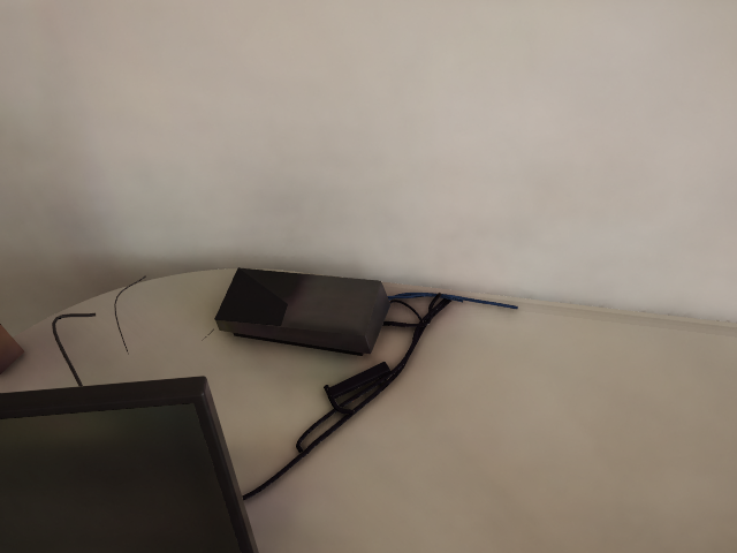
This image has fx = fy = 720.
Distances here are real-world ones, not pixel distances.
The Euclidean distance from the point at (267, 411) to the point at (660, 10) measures 759 mm.
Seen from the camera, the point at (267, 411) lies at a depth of 1110 mm.
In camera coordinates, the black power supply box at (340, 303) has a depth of 1173 mm.
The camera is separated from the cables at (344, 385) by 1110 mm.
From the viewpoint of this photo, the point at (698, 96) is 860 mm away.
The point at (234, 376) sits 1160 mm from the camera.
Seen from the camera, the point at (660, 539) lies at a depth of 924 mm.
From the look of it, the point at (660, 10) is 795 mm from the camera.
